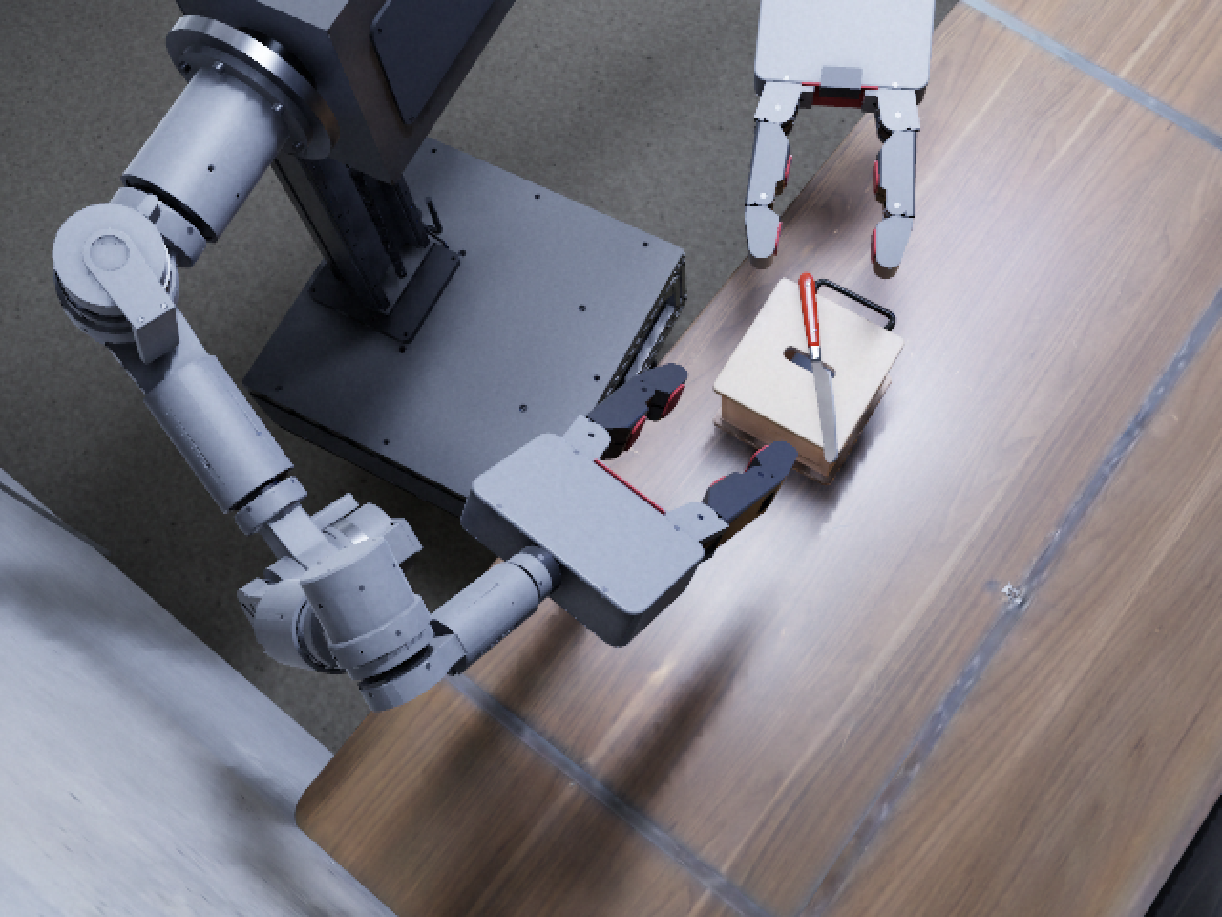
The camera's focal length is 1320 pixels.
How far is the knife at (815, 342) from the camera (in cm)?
145.3
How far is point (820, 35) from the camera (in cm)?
135.0
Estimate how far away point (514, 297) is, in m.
2.08
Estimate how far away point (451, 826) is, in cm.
136.1
